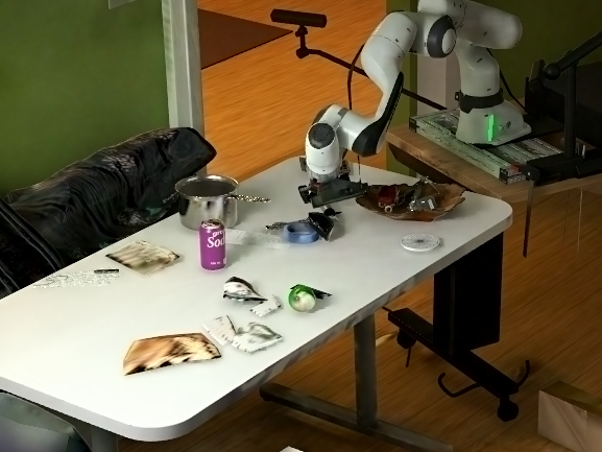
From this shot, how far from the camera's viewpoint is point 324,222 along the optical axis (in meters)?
4.997

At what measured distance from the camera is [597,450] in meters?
5.288

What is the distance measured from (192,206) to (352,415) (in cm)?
91.2

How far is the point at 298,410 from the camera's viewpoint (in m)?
5.579

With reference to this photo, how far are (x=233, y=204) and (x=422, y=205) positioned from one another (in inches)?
20.06

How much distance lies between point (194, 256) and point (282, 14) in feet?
3.655

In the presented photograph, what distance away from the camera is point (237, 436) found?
17.956 feet

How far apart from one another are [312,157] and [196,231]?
1.373ft

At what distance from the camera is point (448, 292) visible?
18.304 ft

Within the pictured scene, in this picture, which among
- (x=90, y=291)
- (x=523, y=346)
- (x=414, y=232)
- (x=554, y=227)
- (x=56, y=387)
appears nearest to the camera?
(x=56, y=387)

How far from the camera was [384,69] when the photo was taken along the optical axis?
16.063ft

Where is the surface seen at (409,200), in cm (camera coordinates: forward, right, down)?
(513.5, 29.7, -6.9)

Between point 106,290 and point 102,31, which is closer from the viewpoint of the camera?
point 106,290

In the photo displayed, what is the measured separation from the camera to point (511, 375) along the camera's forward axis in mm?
5794

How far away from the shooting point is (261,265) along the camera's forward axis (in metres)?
4.802

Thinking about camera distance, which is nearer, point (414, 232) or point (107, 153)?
point (414, 232)

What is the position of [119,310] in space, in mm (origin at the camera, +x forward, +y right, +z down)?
(4573, -443, 206)

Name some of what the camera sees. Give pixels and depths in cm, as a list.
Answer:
- blue tape roll (312,237): 492.0 cm
- beige packet (140,250): 486.2 cm
- purple soda can (214,228): 472.9 cm
- silver metal pot (213,197): 495.4 cm
